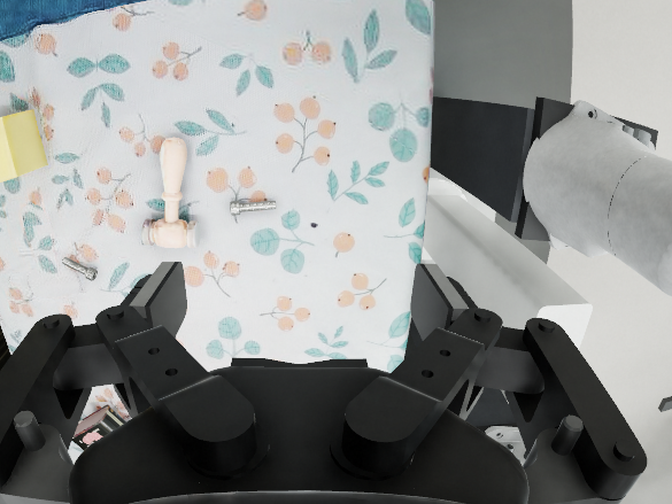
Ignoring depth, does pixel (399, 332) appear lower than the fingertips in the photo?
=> yes
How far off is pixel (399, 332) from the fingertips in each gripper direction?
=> 13.0 centimeters to the right, 21.5 centimeters down, 30.2 centimeters forward
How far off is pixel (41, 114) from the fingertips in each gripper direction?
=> 30.0 centimeters to the left, 7.5 centimeters up, 29.3 centimeters forward
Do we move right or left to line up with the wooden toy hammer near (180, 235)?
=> left
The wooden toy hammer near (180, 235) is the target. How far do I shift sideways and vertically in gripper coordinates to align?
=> 12.7 centimeters to the left, 7.4 centimeters down
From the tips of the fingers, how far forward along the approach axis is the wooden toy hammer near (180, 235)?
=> 26.9 centimeters
